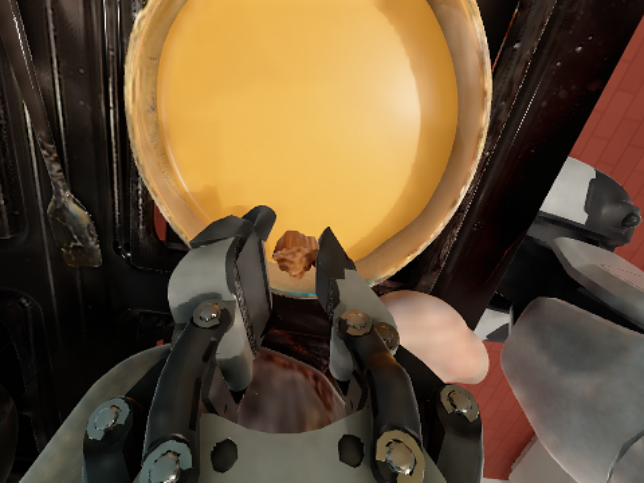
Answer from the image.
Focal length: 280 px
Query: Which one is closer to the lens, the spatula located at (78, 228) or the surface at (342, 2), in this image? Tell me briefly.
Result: The surface at (342, 2), by the look of it.
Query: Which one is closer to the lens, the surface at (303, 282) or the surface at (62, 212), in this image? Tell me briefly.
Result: The surface at (303, 282), by the look of it.
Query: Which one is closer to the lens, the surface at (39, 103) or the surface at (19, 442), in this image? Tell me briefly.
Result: The surface at (39, 103), by the look of it.
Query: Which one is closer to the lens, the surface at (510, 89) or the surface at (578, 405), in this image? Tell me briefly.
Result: The surface at (510, 89), by the look of it.
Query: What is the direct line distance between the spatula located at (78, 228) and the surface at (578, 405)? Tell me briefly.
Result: It's about 53.6 centimeters.
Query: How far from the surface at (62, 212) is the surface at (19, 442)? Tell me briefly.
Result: Around 51.4 centimeters, point to point.
